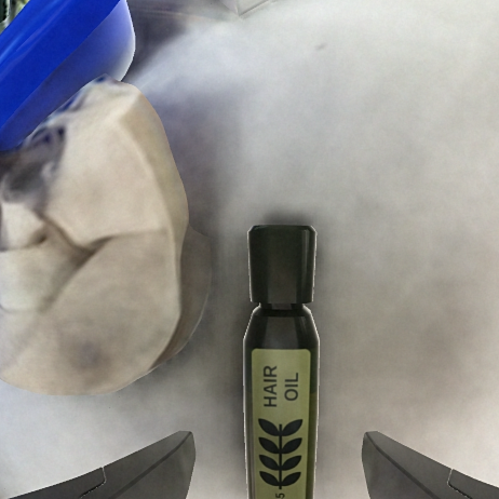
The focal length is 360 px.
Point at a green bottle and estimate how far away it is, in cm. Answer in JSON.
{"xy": [293, 391], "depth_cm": 11.6}
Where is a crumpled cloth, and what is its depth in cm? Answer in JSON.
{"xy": [140, 279], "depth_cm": 9.9}
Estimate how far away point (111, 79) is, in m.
0.073
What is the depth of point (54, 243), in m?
0.102
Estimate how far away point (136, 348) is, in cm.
10.6
